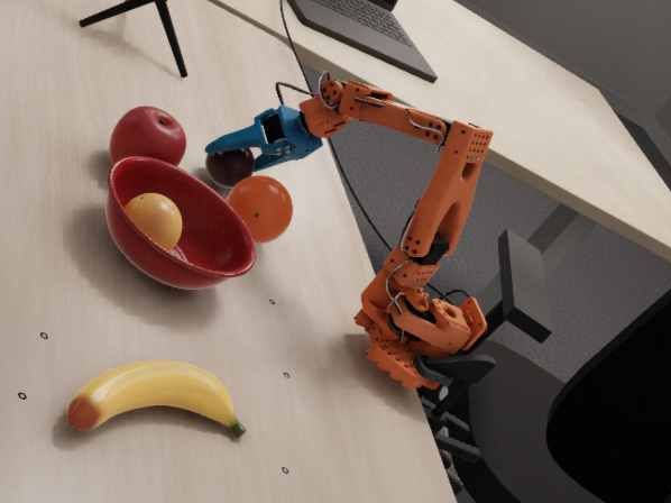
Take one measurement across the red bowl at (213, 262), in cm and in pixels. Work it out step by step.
Physical size: about 15.1 cm
Edge pixels: (107, 183), (243, 273)
Apparent size = sqrt((243 - 107)^2 + (273 - 183)^2) = 163 px
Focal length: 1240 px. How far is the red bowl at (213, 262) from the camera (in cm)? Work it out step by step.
Depth = focal length * physical size / apparent size = 1240 * 15.1 / 163 = 114.9 cm
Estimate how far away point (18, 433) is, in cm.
90.5
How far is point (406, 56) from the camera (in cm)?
218.9
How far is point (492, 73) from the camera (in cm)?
252.4
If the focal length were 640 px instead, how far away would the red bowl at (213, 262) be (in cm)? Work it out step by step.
Depth = focal length * physical size / apparent size = 640 * 15.1 / 163 = 59.3 cm
